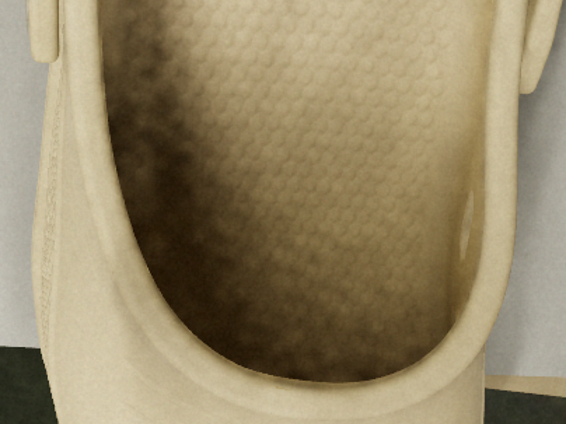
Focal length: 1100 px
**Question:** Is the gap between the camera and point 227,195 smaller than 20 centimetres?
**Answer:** No

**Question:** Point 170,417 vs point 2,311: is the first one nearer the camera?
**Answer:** Yes

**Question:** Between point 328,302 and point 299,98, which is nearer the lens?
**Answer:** Point 299,98

